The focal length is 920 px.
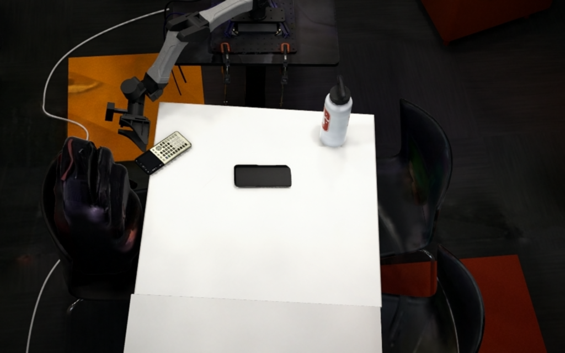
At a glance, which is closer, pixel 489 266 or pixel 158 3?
pixel 489 266

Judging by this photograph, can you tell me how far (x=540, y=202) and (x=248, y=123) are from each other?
4.842 ft

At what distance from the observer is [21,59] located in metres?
4.288

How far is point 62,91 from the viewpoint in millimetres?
4194

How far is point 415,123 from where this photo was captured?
3279 millimetres

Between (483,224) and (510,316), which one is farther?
(483,224)

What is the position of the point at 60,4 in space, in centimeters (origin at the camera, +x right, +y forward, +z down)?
(-108.4, 450.7, -84.2)

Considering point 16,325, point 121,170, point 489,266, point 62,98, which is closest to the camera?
point 121,170

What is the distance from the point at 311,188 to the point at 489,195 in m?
1.208

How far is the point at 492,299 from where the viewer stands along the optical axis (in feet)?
12.129

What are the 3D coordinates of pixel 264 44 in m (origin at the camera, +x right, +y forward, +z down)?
(-0.066, 3.311, -0.472)

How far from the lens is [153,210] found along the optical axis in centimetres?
299.4

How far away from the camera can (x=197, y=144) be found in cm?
315.8

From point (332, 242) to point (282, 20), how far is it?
2.883 feet

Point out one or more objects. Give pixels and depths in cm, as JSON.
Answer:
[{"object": "chair", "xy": [403, 211], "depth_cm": 337.0}, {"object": "black bottle lid", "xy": [337, 97], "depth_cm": 300.7}, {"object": "white water bottle", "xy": [331, 132], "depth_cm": 312.1}]

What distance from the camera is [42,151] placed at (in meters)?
3.996

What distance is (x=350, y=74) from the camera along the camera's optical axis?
171.16 inches

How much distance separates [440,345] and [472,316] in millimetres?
271
